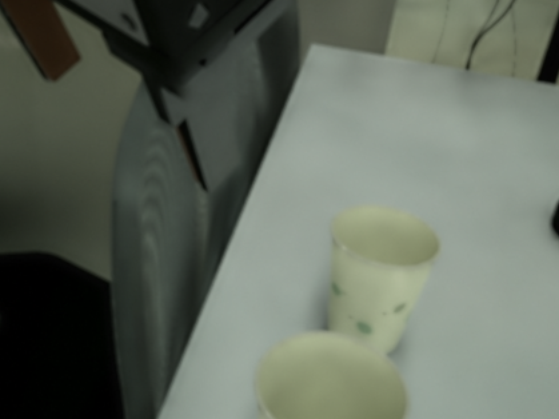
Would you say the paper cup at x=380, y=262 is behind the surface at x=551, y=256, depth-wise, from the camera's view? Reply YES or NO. NO
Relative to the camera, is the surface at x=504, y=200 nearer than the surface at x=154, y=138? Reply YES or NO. NO
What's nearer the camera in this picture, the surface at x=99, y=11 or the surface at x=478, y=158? surface at x=99, y=11
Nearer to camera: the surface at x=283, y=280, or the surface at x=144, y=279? surface at x=144, y=279
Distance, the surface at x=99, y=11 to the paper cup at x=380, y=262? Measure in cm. 37.3
